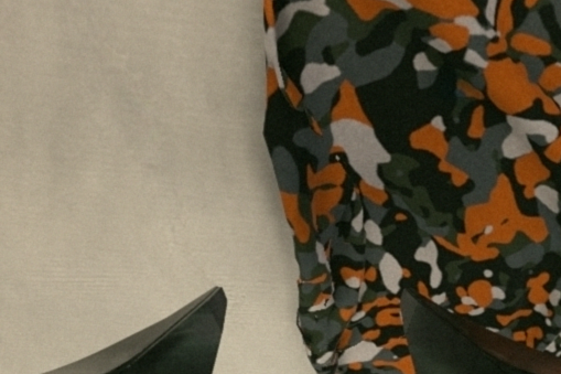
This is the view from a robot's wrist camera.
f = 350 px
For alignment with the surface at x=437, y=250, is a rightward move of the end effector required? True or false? True.
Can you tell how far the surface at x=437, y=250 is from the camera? About 23.6 centimeters.
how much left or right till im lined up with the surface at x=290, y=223 I'd say 0.9 centimeters left.
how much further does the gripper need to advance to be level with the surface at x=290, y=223 The surface at x=290, y=223 is 4.4 centimeters ahead.
